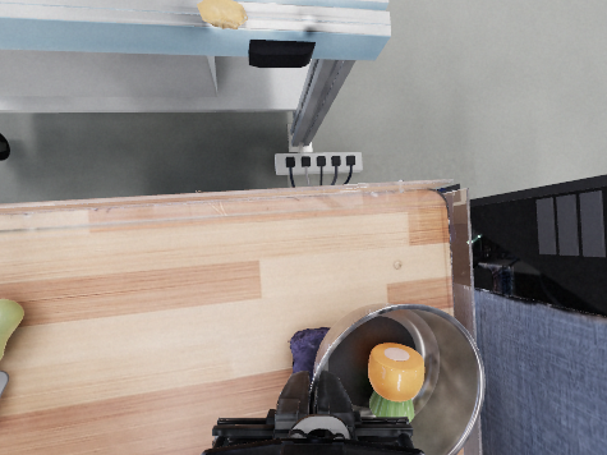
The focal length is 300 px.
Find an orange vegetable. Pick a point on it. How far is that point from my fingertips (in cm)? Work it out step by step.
Where the fingertips would meet: pixel (314, 387), depth ≈ 19.8 cm
Orange vegetable: pixel (395, 362), depth ≈ 20.2 cm
Forward = object depth - fingertip depth = 20.2 - 19.8 = 0.4 cm
Right of the fingertips ≈ 5.3 cm
Down from the fingertips ≈ -1.5 cm
Straight-line distance = sqrt(forward^2 + right^2 + down^2) = sqrt(0.4^2 + 5.3^2 + (-1.5)^2) = 5.5 cm
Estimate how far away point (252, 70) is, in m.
0.563
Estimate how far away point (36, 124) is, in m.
0.659
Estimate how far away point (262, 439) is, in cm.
15.3
